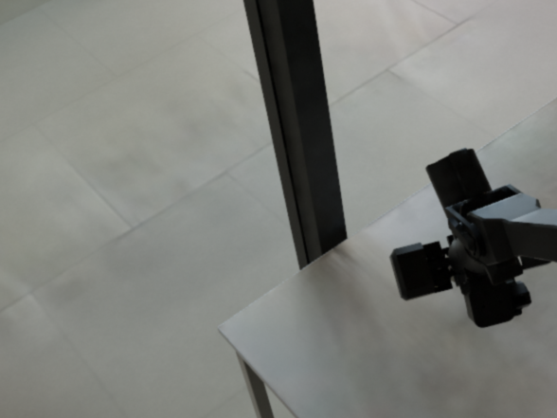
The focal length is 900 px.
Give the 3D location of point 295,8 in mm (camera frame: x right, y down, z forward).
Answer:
(19, -227, 1019)

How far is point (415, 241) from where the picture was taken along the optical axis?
126.1 cm

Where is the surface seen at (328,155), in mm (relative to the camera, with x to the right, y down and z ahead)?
(66, -70, 1197)

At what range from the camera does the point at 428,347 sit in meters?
1.138

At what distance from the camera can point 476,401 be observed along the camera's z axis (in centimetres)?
107.6

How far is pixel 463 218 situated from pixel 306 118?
29.0 cm

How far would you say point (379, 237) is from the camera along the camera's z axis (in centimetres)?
127.5

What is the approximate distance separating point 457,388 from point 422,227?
0.264 meters

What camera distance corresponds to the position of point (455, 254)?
1.020m

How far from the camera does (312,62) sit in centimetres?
108.3

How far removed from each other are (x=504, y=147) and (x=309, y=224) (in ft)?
1.077

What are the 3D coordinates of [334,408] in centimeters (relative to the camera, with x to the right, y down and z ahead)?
(6.8, 24.2, 109.9)

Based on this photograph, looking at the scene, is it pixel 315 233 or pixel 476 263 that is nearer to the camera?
pixel 476 263

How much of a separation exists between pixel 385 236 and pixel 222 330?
265mm

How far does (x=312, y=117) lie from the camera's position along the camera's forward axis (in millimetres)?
1136

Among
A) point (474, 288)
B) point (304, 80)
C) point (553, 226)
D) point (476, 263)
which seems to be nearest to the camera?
point (553, 226)

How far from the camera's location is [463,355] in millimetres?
1122

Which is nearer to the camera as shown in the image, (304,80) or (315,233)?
(304,80)

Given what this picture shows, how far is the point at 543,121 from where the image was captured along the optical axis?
1.385 meters

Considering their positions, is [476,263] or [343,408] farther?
[343,408]

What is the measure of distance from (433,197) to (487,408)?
35.2 centimetres

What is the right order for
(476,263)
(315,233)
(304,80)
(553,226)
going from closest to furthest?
(553,226), (476,263), (304,80), (315,233)

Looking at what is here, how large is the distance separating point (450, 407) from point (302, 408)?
0.584 feet
